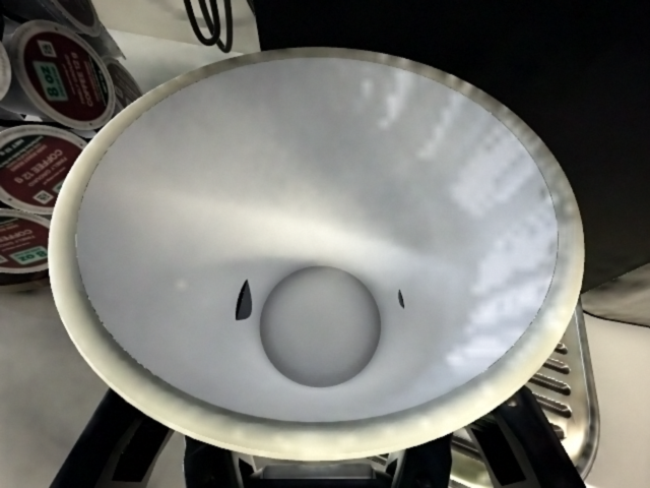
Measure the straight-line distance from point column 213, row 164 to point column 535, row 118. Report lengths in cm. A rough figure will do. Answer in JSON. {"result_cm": 11}
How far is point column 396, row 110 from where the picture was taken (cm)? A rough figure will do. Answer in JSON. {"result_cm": 8}
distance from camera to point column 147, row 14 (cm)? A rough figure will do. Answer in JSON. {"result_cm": 41}
